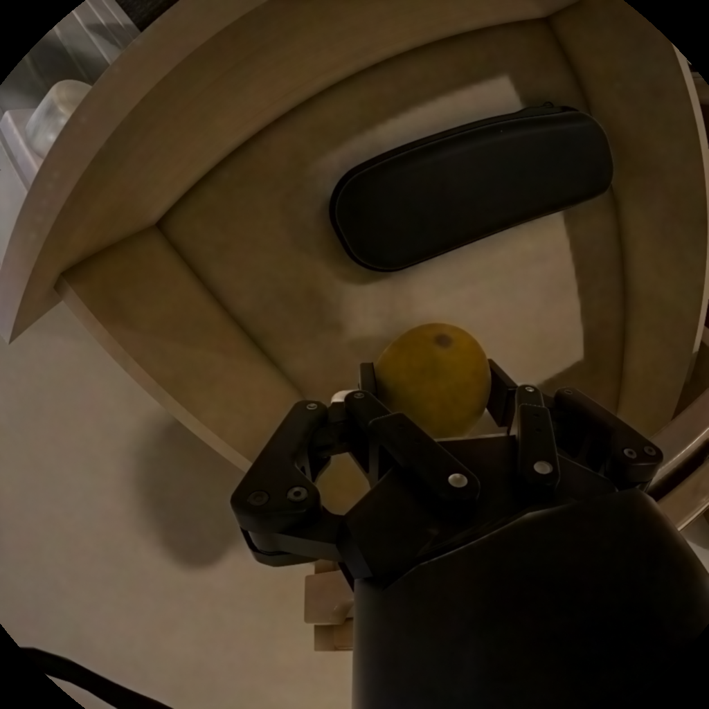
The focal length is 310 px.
the black glasses case at [528, 178] observed depth: 12 centimetres
the surface at [615, 327] distance to camera: 22 centimetres
the surface at [69, 316] camera depth: 20 centimetres
the surface at [279, 590] rearward offset from the surface at [230, 377]: 10 centimetres
closer to camera (the surface at [217, 651] vs the surface at [631, 172]): The surface at [631, 172]
line length the surface at [615, 327] to the black glasses case at [528, 178]: 20 centimetres
